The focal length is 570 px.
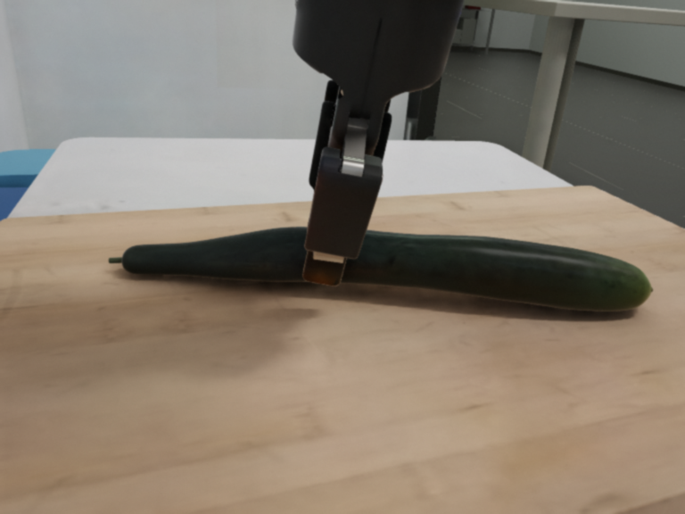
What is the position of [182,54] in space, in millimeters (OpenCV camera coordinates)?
(-297, -374, 1059)

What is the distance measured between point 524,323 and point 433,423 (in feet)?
0.383

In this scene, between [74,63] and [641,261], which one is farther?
[74,63]

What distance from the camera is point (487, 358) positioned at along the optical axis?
0.315 meters

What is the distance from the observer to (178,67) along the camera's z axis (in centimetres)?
106.7

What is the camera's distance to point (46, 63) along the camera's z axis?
101.3 centimetres

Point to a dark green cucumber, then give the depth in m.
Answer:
[546, 273], 0.345 m

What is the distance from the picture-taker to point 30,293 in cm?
34.1

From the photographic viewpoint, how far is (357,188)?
244 mm

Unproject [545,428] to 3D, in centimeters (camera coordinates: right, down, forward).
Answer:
(9.5, 8.0, 26.7)

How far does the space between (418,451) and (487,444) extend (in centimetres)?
3.2

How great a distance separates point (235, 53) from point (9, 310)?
864mm

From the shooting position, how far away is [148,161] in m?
0.650

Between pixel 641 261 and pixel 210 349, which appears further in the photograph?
pixel 641 261

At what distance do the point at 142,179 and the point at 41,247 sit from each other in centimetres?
21.2

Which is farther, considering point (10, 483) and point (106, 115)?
point (106, 115)

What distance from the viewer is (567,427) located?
268 millimetres

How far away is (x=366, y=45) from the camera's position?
0.777 feet
